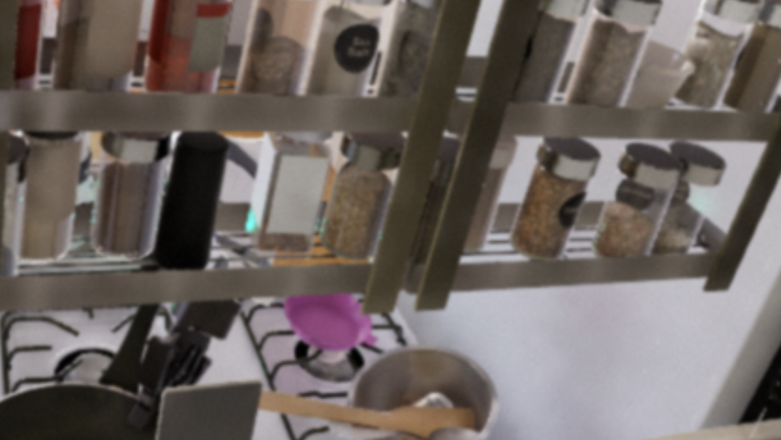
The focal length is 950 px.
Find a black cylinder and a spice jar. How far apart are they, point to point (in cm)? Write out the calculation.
Black cylinder: at (184, 183), depth ≈ 59.6 cm
Spice jar: at (535, 215), depth ≈ 71.6 cm
Offset across the image ≈ 25.4 cm
Depth offset = 71.6 - 59.6 = 12.0 cm
Straight-line distance = √(offset across the image² + depth offset²) = √(25.4² + 12.0²) = 28.1 cm
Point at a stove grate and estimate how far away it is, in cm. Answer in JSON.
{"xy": [17, 318], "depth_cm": 123.1}
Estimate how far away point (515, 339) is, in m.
1.30
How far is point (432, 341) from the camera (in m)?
1.51
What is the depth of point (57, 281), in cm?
57.2
